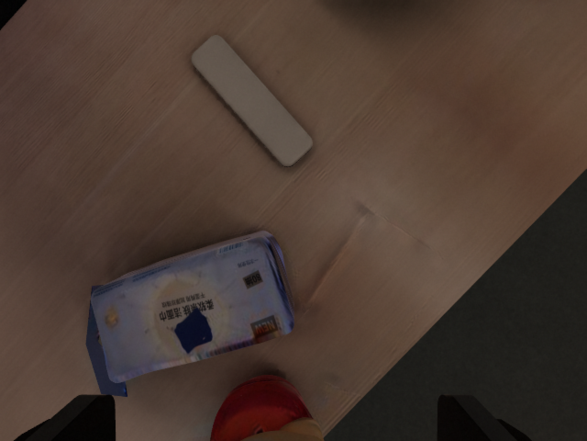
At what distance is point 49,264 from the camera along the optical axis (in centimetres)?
38.1

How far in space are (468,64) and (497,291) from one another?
1.011 m

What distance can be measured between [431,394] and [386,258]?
1025 mm

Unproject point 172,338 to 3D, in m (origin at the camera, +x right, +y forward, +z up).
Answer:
(-0.116, 0.298, -0.113)

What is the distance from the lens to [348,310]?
37.8cm

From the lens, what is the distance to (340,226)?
375 millimetres

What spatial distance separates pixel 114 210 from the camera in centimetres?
37.9

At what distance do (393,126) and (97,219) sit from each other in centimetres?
37.5

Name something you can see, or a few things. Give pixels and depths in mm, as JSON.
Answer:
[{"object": "long case", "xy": [284, 130], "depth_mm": 354}, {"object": "blue tissue pack", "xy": [206, 281], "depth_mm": 299}]

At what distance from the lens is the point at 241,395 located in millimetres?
330

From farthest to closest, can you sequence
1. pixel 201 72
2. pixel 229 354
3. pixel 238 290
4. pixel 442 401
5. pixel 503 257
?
pixel 503 257 > pixel 229 354 > pixel 201 72 > pixel 238 290 > pixel 442 401

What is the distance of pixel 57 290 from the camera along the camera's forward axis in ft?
1.252

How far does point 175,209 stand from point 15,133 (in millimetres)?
216

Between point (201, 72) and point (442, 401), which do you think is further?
point (201, 72)

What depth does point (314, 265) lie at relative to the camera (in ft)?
1.237

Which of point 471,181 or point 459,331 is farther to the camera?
point 459,331

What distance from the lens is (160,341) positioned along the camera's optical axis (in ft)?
0.980

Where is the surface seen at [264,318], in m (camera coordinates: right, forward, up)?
(-0.027, 0.295, -0.093)
